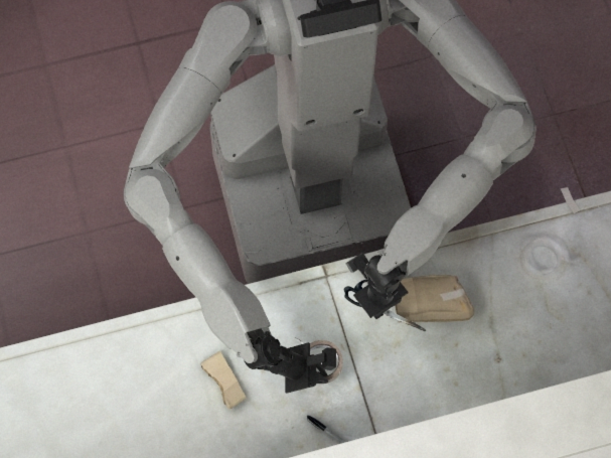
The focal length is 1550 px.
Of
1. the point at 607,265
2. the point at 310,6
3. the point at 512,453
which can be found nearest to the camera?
the point at 512,453

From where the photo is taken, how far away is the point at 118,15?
4.96 meters

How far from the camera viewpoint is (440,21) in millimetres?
3469

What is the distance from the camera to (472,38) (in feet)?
11.30

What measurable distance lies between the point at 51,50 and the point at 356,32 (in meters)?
1.77

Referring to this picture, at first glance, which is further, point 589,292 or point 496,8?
point 496,8

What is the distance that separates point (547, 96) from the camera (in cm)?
485.4

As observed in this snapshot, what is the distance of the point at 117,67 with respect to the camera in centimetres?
488.1

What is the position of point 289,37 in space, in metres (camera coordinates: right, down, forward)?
(-0.036, -0.430, 3.477)

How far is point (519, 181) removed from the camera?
4.74m

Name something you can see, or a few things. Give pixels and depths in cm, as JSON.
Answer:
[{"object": "beige tape roll", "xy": [321, 344], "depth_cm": 348.2}]

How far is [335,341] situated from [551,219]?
602 millimetres

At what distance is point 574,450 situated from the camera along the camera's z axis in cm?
290.6

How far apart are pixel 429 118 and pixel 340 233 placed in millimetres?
625

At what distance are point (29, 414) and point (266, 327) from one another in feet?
1.96

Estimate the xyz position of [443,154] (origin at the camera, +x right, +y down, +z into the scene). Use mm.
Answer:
(425, -230, 4770)

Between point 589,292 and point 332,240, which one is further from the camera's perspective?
point 332,240

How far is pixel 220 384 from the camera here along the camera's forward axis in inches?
138.22
